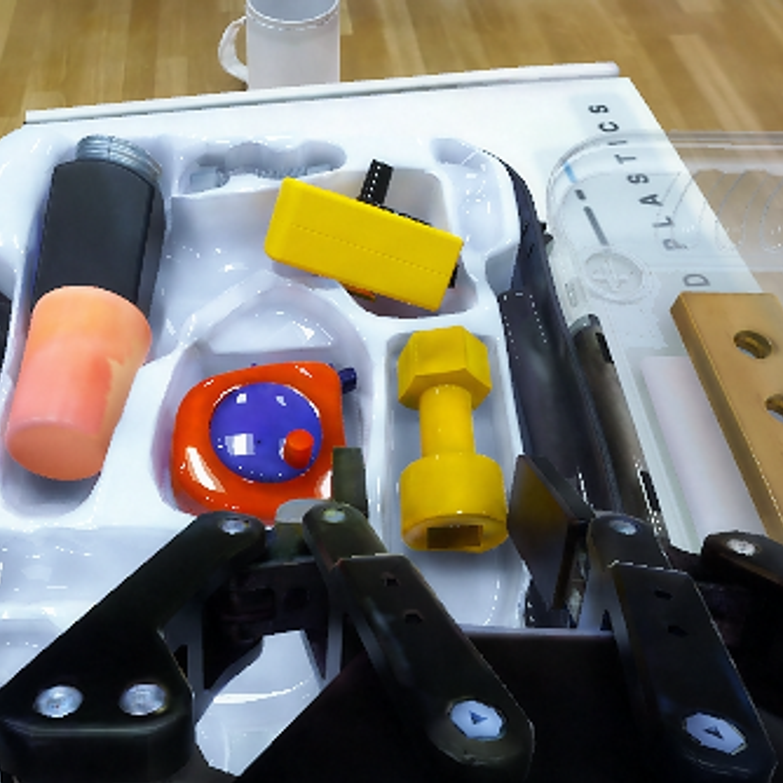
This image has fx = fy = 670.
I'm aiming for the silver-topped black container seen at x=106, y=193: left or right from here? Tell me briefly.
Left, as far as I can tell.
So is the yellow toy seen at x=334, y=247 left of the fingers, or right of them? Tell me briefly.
Left for the yellow toy seen at x=334, y=247.
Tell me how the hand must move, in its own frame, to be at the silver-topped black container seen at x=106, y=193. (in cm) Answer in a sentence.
Using the gripper's own axes, the move from the fingertips to the silver-topped black container seen at x=106, y=193 is 10 cm left, 7 cm up and 9 cm forward.
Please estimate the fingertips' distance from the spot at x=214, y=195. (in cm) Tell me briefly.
About 14 cm.
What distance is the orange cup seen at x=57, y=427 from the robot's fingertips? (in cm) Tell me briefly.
roughly 11 cm
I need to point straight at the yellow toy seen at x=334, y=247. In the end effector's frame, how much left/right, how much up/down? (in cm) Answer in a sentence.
In the gripper frame, pointing the fingers straight at the yellow toy seen at x=334, y=247 calls for a shift of 3 cm left and 5 cm up.
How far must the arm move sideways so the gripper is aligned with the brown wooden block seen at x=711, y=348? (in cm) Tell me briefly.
About 12 cm right.
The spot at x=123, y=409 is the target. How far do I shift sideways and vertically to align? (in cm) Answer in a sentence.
The move is 9 cm left and 1 cm up.
